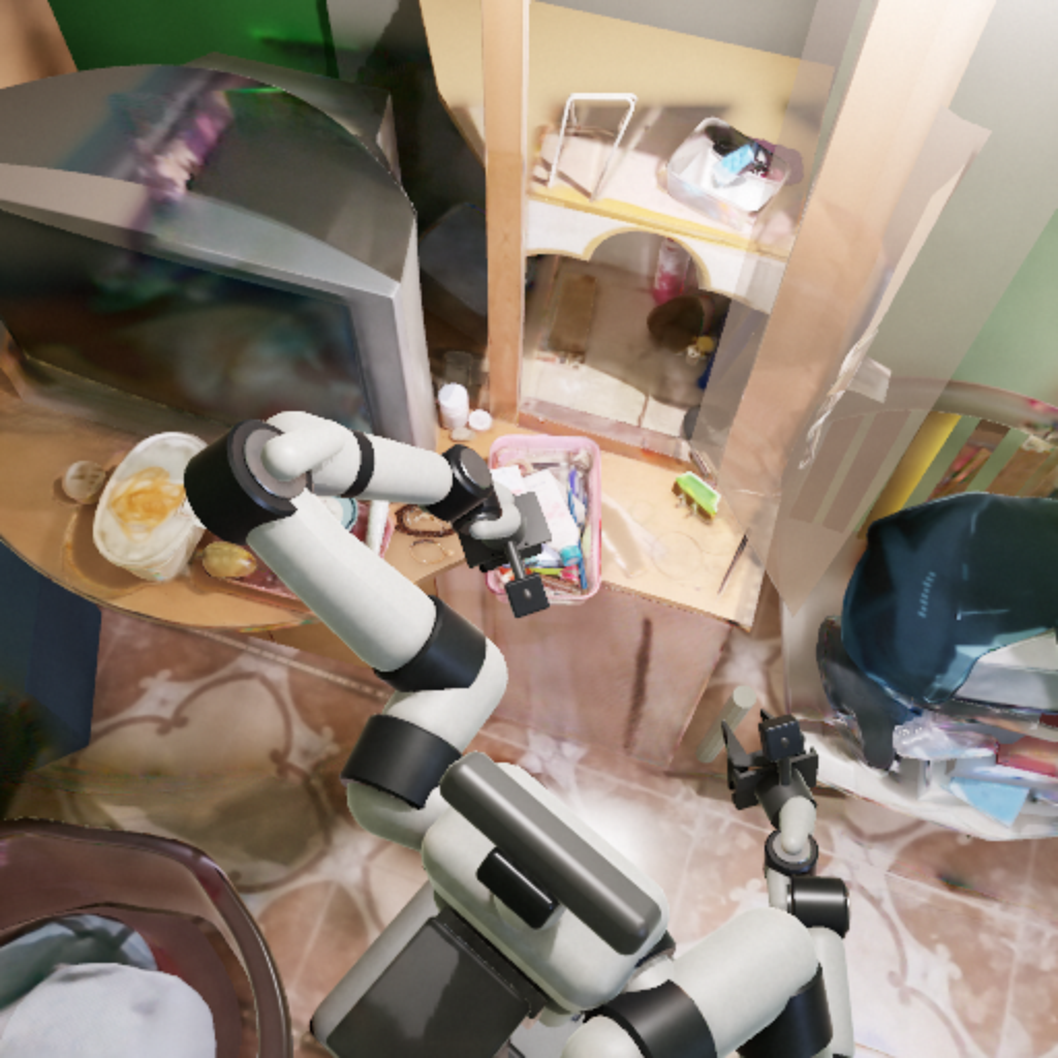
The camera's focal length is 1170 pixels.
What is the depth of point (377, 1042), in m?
0.916
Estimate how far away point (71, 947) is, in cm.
183.0
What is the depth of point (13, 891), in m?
1.971
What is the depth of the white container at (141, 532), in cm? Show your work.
True size ≈ 20.0 cm
Edge pixels: (125, 567), (192, 434)
Apparent size = √((192 - 125)² + (567 - 434)²) = 149 px
Distance = focal length · true size / apparent size = 1170 · 20.0 / 149 = 157.0 cm
